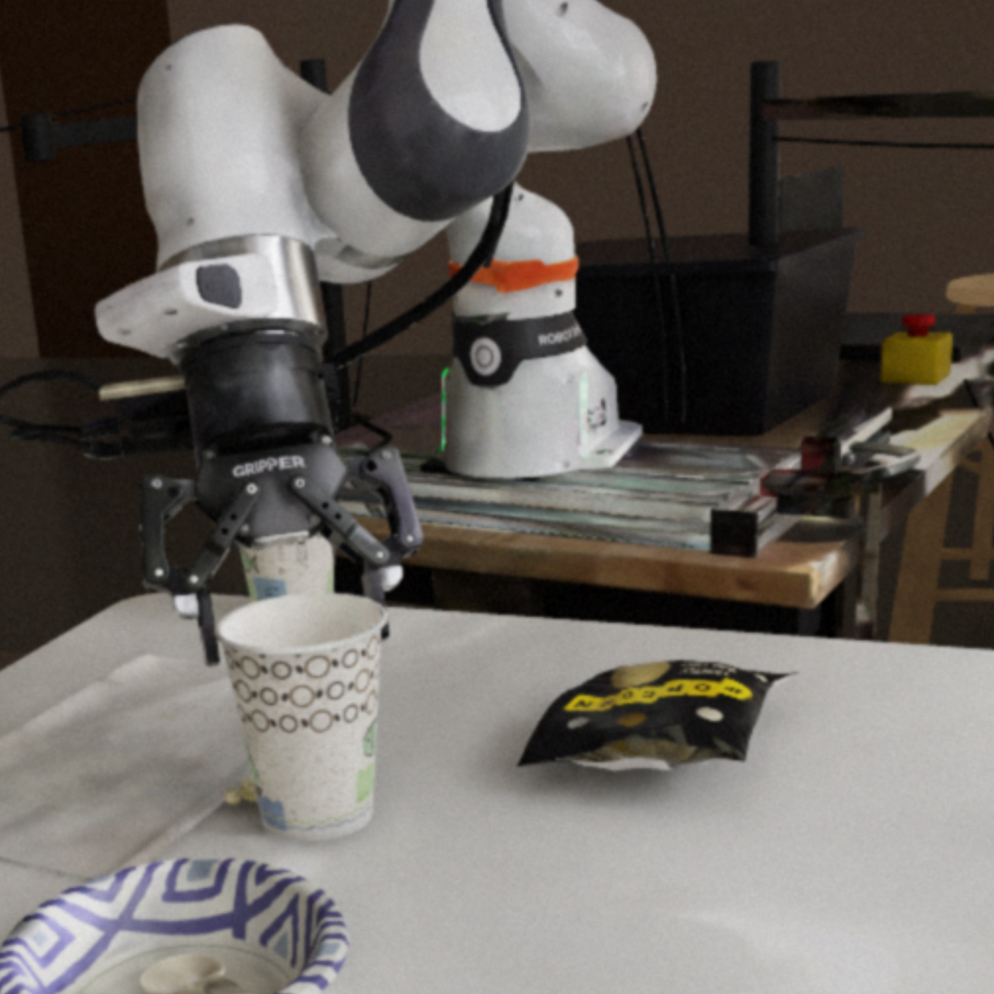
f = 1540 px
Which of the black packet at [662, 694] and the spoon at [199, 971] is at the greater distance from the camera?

the black packet

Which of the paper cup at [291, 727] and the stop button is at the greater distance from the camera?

the stop button

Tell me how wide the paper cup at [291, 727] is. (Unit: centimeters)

about 7.1 centimeters

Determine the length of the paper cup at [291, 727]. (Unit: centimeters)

about 13.3 centimeters

